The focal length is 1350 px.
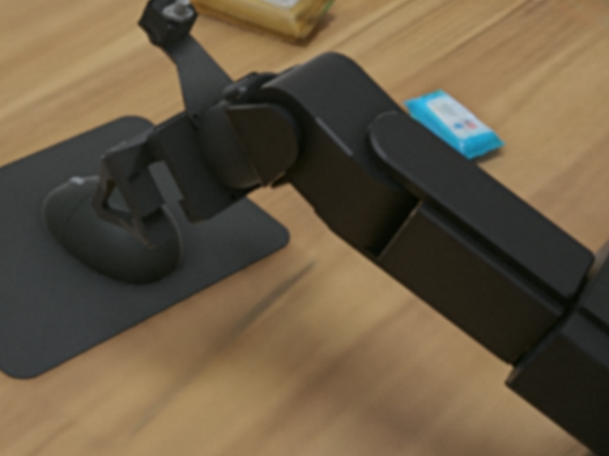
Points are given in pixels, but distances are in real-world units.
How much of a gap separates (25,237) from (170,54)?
23.9 cm

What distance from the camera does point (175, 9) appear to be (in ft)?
2.761

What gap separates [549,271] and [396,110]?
0.132 meters

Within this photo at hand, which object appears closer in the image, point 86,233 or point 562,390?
point 562,390

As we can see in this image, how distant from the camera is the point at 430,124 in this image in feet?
3.849

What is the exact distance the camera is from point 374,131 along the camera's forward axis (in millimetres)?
767

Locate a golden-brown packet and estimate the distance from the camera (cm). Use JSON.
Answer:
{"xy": [258, 0], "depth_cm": 127.1}

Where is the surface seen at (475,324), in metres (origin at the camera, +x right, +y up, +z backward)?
(0.100, -0.057, -0.792)

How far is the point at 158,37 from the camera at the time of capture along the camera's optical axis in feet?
2.808

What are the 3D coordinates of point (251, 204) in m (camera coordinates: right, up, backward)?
(-0.042, 0.019, -1.080)

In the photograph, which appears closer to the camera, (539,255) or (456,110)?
(539,255)

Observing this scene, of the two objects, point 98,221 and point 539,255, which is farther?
point 98,221

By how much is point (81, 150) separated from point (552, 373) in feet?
1.623

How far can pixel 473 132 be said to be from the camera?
45.74 inches

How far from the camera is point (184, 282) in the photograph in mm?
1001

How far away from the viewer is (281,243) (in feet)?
3.437

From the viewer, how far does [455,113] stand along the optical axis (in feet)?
3.874

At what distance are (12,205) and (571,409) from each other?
48.4cm
